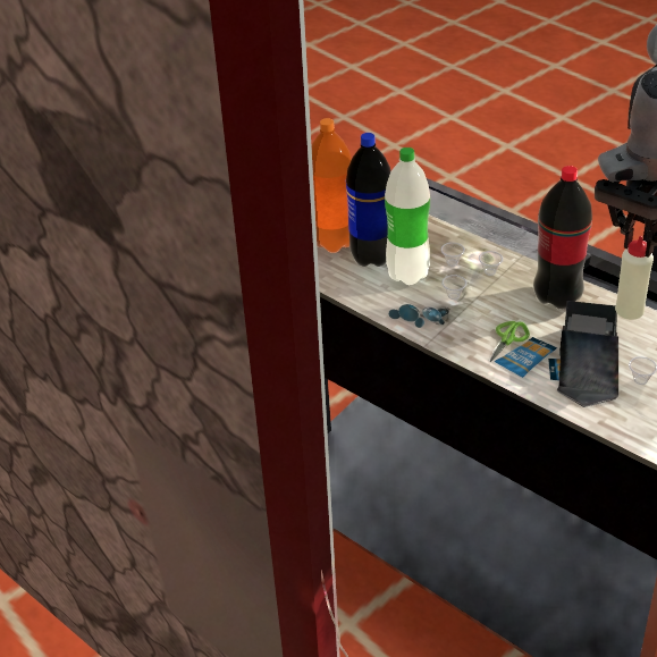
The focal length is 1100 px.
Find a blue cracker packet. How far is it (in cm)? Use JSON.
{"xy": [530, 351], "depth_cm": 222.9}
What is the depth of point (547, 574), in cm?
283.6
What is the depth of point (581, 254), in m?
2.24
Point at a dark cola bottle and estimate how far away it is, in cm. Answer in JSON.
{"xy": [567, 255], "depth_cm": 223.1}
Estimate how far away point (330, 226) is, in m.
2.49
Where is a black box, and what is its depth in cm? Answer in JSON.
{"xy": [579, 376], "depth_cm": 214.9}
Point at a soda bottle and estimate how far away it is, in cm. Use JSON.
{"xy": [403, 182], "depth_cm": 227.4}
